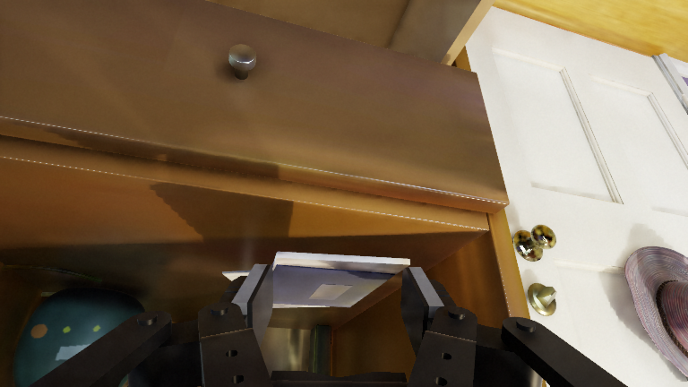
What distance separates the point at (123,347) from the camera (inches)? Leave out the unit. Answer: 3.6
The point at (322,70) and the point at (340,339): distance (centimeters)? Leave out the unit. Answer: 38.9
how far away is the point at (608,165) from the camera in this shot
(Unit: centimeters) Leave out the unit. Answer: 100.8
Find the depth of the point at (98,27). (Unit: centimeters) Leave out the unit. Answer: 20.7
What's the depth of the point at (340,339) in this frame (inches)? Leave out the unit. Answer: 20.1
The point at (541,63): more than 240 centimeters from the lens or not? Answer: No
